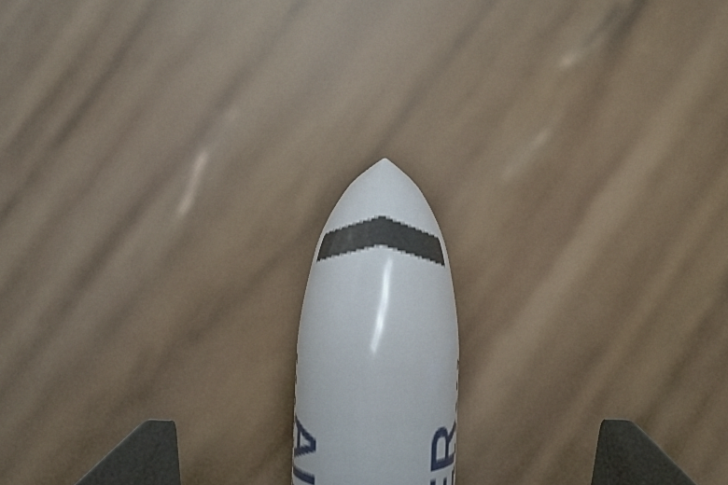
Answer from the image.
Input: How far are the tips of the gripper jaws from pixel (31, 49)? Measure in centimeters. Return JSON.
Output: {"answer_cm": 7.0}
